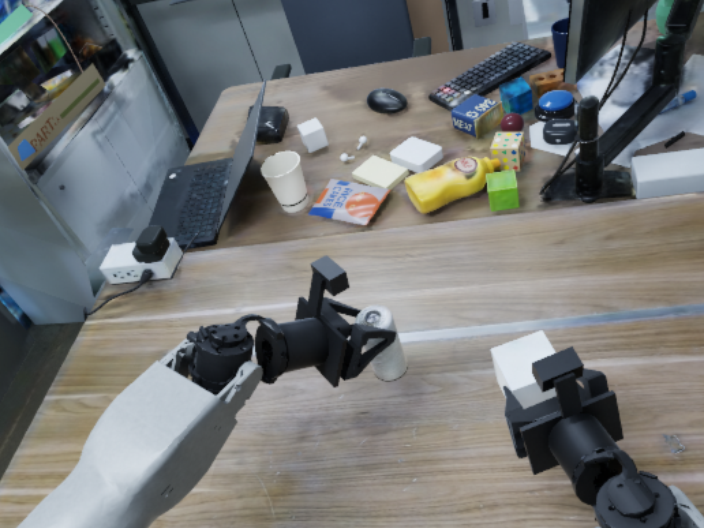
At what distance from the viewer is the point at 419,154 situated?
1.411m

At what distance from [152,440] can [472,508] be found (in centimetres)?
41.0

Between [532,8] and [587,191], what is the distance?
1162mm

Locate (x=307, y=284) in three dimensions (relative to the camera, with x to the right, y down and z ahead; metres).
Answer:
(-0.079, 0.037, 1.188)

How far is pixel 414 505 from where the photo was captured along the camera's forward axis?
83.6cm

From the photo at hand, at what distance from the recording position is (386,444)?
0.911 metres

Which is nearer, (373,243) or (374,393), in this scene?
(374,393)

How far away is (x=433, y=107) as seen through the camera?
1.581m

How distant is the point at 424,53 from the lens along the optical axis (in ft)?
7.020

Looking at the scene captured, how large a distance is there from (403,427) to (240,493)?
243mm

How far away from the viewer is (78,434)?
1.073 metres

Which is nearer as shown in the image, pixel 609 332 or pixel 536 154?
pixel 609 332

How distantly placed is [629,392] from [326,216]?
2.313ft

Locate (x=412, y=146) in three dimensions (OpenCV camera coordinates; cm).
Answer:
(13.2, -25.5, 143.9)

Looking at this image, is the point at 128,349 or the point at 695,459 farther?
the point at 128,349

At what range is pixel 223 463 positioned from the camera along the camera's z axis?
3.148 feet

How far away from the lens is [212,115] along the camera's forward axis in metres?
1.842
